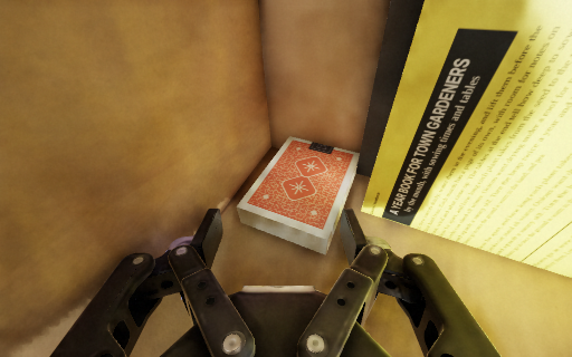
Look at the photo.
Operator: What would it take, sideways and vertically, for the arm to point at the surface at x=261, y=152? Roughly is fine.
Robot: left 2 centimetres; up 2 centimetres
Operator: Distance from the jaw tips to the surface at x=287, y=107 along the approach axis? Roughly is fine.
Robot: 6 centimetres
Operator: Forward distance along the approach axis, fingertips to the surface at x=261, y=152? Roughly is fine.
Robot: 7 centimetres
Operator: Please give the three-axis offset from the jaws to the surface at x=265, y=136. Roughly is fine.
Robot: left 2 centimetres; up 3 centimetres; forward 7 centimetres
Operator: In the image, to point at the surface at x=287, y=107, up or down for the end effector?
Robot: up
